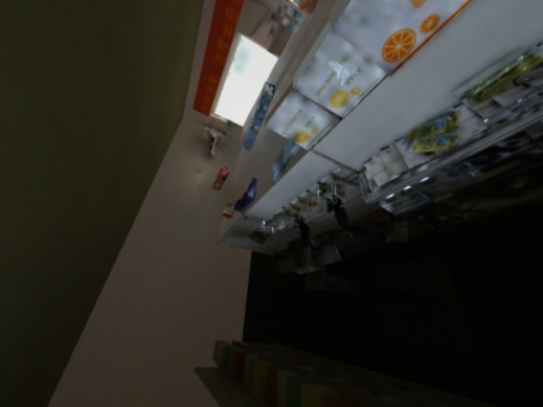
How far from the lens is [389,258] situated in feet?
7.19

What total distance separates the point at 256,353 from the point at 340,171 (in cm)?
205.0

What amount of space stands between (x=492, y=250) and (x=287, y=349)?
95.38 inches

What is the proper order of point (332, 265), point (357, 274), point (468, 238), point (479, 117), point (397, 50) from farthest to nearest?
point (332, 265) > point (357, 274) > point (468, 238) > point (479, 117) > point (397, 50)

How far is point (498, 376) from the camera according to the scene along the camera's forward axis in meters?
1.39

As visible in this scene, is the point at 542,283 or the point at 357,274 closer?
the point at 542,283

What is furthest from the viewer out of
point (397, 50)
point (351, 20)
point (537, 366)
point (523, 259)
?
point (523, 259)

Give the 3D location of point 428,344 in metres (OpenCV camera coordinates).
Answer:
(1.126, 1.018, 1.524)

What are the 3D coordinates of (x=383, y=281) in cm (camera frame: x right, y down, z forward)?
(103.5, 72.8, 192.2)

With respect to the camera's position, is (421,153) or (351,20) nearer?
(351,20)

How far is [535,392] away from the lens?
127.0 centimetres

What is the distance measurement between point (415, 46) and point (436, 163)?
566 mm

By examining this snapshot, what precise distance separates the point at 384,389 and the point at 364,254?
4.280ft

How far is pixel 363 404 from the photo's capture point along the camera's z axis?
3.535ft

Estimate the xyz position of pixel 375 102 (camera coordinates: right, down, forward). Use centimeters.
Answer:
(52.8, -52.8, 102.8)

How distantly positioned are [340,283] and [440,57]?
1.24 meters

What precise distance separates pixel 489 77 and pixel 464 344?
1.56 metres

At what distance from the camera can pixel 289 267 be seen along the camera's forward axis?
1330 millimetres

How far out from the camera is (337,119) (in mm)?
1126

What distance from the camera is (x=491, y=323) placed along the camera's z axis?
1480mm

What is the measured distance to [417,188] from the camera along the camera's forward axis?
124.8 cm

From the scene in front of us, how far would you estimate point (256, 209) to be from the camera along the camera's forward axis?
2106mm

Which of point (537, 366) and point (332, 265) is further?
point (332, 265)
